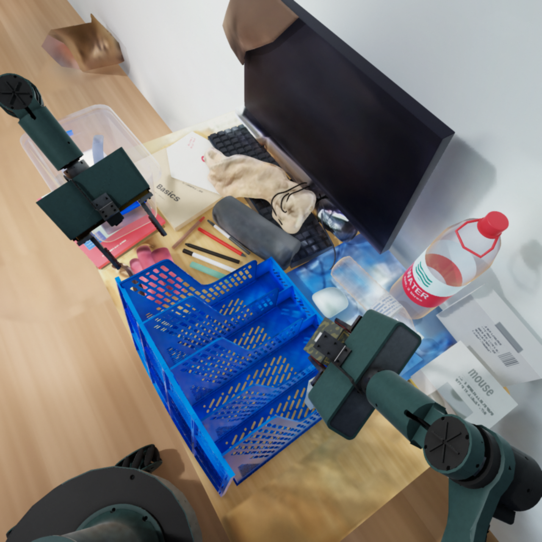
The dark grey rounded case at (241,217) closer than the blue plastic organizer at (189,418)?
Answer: No.
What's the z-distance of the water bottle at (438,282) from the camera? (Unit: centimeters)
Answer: Approx. 69.6 centimeters.
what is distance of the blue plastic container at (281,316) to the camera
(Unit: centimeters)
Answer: Approx. 85.7 centimeters.
